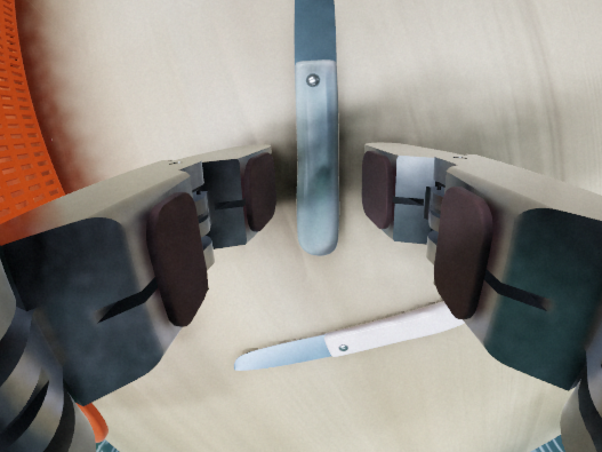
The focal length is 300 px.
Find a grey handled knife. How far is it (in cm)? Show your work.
Pixel: (318, 81)
Edge pixels: (296, 103), (338, 102)
Apparent size = sqrt((338 - 296)^2 + (103 - 102)^2) = 42 px
True size ≈ 2.0 cm
Depth = focal length * true size / apparent size = 300 * 2.0 / 42 = 14.3 cm
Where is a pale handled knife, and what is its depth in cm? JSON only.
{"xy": [360, 334], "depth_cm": 17.9}
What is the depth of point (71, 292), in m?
0.04
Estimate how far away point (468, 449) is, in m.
0.26
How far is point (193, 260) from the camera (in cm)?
6.8
